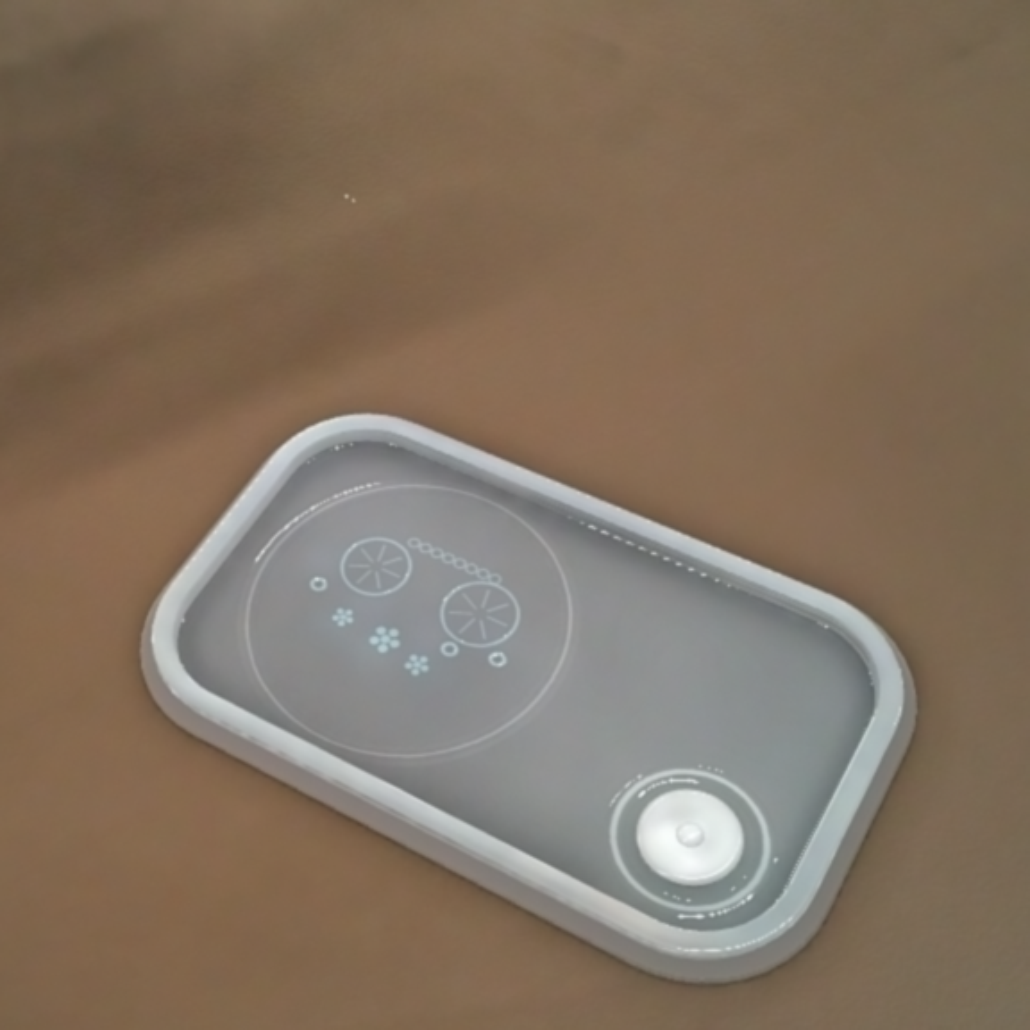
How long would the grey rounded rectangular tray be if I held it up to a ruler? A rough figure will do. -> 19 cm
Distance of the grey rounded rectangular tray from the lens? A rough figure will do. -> 42 cm
